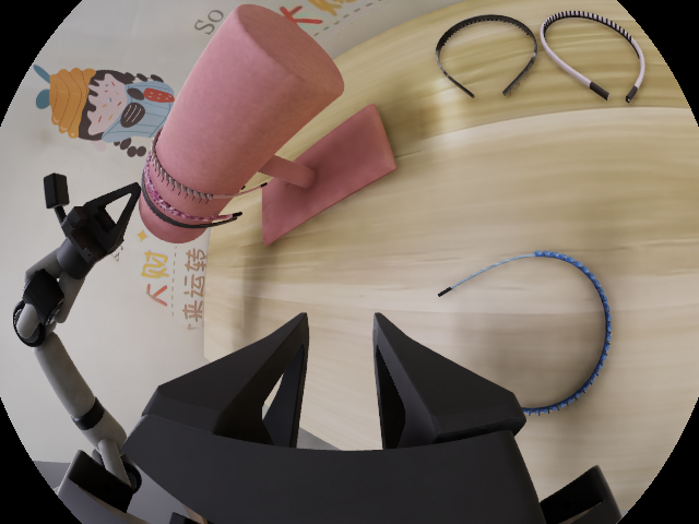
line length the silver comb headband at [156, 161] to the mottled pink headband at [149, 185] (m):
0.035
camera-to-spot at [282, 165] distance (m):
0.283
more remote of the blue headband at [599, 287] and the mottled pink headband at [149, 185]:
mottled pink headband
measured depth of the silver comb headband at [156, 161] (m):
0.183
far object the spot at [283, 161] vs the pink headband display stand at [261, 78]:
spot at [283, 161]
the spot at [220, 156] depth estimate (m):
0.176
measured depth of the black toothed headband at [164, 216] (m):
0.230
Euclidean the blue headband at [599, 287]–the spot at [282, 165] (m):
0.332
